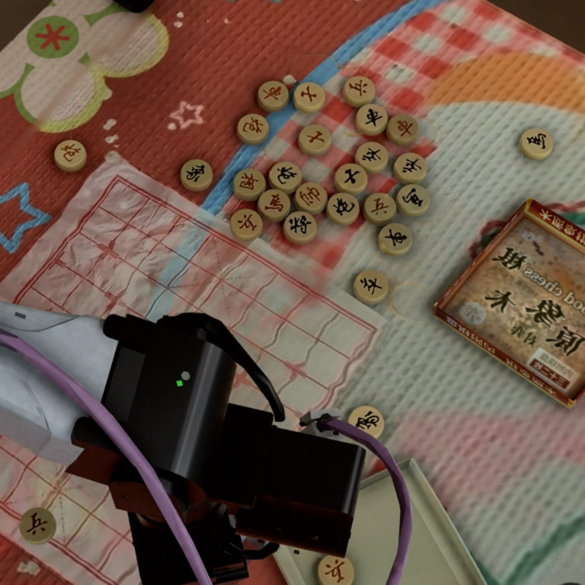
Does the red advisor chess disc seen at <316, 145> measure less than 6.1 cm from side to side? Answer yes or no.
Yes
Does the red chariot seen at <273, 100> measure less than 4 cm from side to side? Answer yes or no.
Yes
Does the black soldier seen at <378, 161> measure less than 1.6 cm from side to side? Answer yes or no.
No
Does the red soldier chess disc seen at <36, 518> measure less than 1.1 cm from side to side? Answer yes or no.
No
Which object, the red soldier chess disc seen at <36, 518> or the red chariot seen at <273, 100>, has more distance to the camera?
The red chariot
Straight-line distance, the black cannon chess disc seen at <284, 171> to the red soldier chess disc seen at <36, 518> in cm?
34 cm
